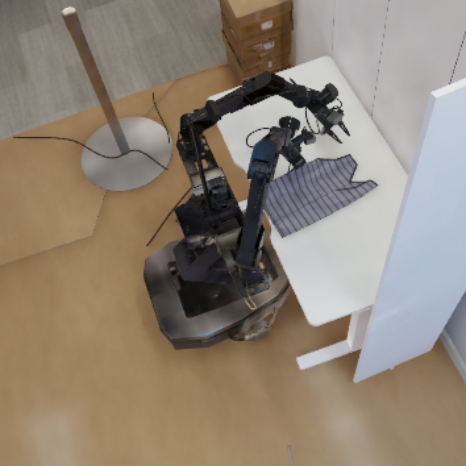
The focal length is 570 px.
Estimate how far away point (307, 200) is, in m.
2.218
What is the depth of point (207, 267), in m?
2.486
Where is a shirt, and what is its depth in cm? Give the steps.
Location: (331, 178)
Endpoints: (268, 215), (356, 167)
Apparent size = √((356 - 268)² + (215 - 167)²) = 100 px
Real size ≈ 40.4 cm
Depth = focal length × real size / apparent size = 570 × 40.4 / 100 = 230.3 cm
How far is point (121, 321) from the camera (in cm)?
295.0
